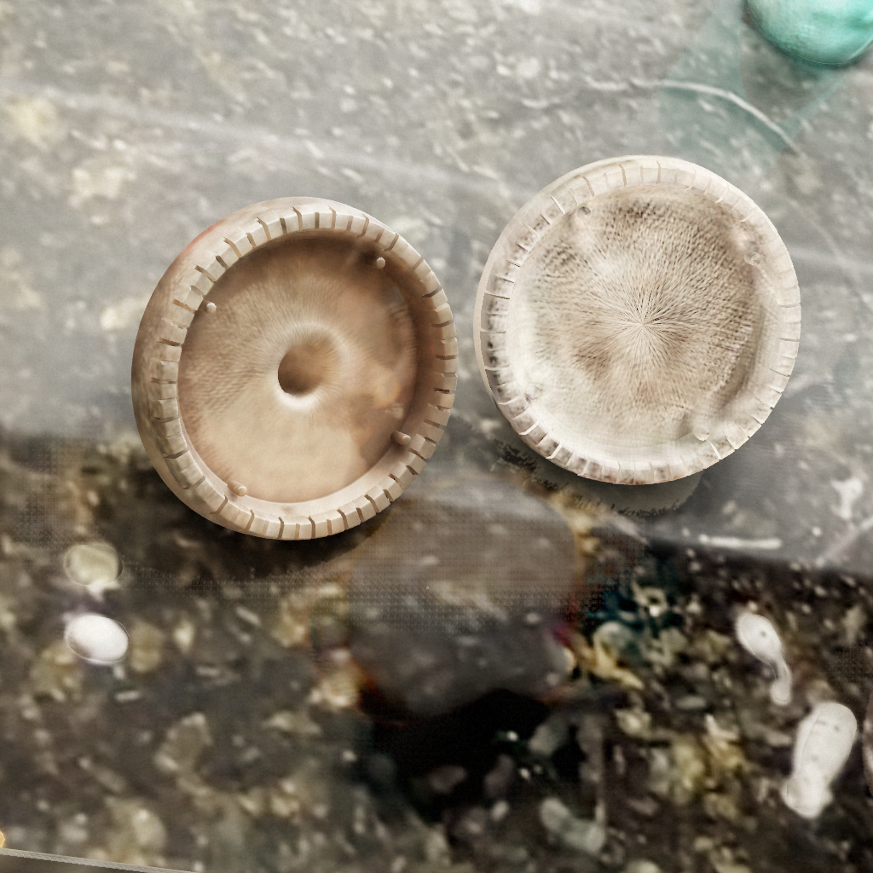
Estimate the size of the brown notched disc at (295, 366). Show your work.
Real size ≈ 8.1 cm
Edge pixels: (217, 524), (371, 216)
Size in the image = sqrt((371 - 217)^2 + (524 - 216)^2) = 344 px
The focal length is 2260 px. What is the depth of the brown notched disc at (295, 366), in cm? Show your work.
Distance = focal length * real size / size in the image = 2260 * 8.1 / 344 = 53.2 cm
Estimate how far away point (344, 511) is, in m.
0.547
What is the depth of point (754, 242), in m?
0.576
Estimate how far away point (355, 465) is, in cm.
55.3
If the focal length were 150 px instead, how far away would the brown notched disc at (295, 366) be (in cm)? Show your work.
Distance = focal length * real size / size in the image = 150 * 8.1 / 344 = 3.5 cm
